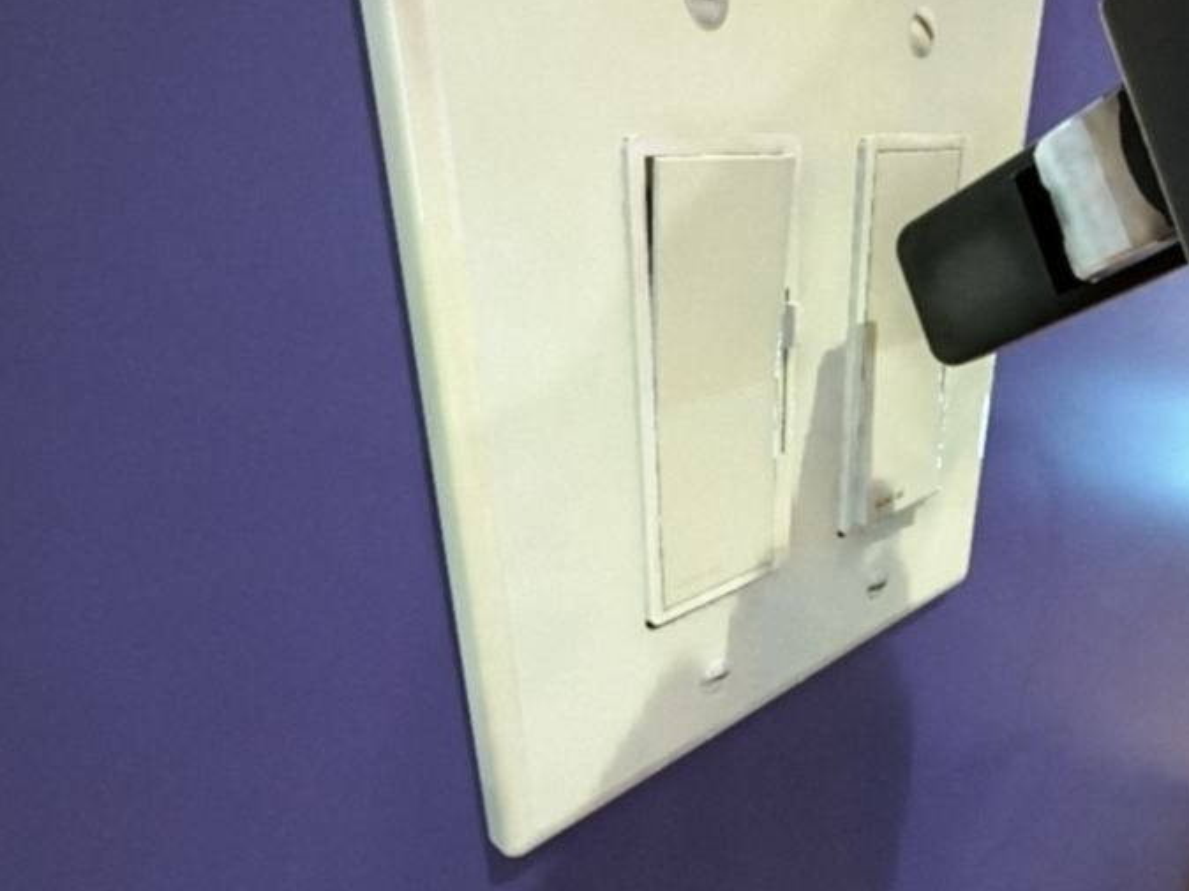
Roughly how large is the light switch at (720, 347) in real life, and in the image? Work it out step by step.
Real size ≈ 6.2 cm
Edges: (717, 587), (724, 155)
Size in the image = √((724 - 717)² + (587 - 155)²) = 432 px
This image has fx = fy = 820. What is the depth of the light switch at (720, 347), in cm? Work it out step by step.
Depth = focal length × real size / size in the image = 820 × 6.2 / 432 = 11.8 cm
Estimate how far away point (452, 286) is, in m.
0.09
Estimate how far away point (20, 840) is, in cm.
8.2
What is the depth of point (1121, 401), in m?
0.24
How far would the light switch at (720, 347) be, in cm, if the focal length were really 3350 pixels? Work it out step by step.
Depth = focal length × real size / size in the image = 3350 × 6.2 / 432 = 48.1 cm
